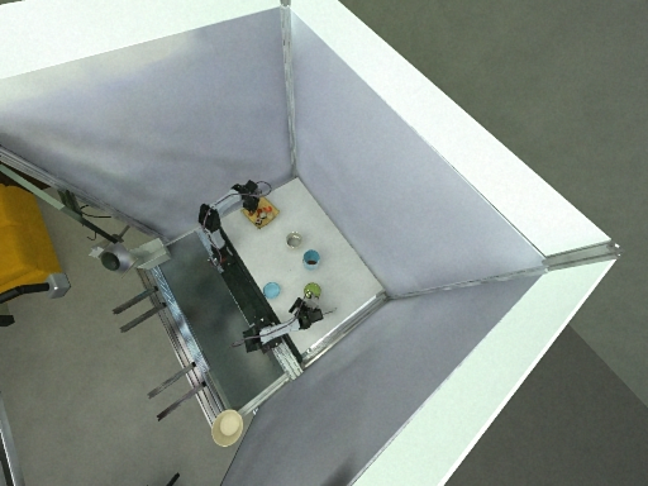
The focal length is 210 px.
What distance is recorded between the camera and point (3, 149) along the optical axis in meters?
0.64

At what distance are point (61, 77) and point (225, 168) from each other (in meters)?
0.68

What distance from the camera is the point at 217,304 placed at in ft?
4.37

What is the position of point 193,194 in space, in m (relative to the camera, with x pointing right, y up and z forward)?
(-0.807, 0.300, 1.273)

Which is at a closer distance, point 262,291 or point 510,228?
point 510,228

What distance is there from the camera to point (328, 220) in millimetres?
1600

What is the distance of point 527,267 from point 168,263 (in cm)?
180.2

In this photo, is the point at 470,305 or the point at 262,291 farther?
the point at 262,291

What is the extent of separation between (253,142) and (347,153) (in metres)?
0.61

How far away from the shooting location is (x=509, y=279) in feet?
1.97

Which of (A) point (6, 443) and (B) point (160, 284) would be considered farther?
(B) point (160, 284)

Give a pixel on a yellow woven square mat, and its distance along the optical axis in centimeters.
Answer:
(246,213), 153.7 centimeters

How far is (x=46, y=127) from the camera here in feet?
2.23

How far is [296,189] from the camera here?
5.467 ft

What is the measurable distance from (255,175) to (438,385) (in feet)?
4.88

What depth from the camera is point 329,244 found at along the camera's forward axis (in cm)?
153.6

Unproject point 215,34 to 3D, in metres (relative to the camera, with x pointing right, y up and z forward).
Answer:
(-0.391, 0.753, 0.747)

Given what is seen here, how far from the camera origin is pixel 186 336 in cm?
125.4
